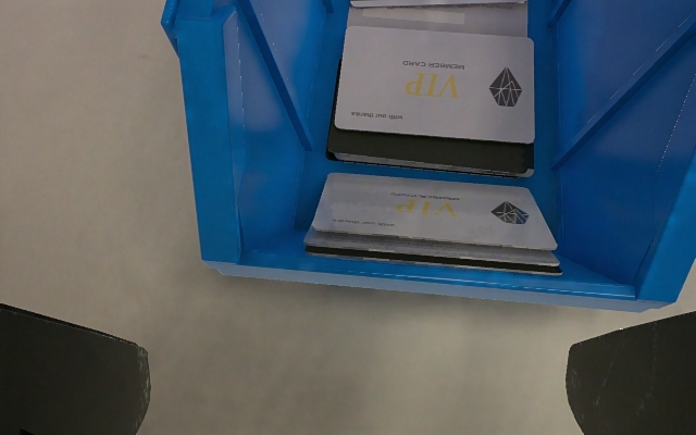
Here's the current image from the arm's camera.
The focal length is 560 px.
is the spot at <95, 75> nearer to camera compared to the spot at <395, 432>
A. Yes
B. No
B
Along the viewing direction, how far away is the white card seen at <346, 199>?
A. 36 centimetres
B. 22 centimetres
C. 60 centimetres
B
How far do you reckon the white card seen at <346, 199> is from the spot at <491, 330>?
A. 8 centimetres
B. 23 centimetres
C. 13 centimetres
A
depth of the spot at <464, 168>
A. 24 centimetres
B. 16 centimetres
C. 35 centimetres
A
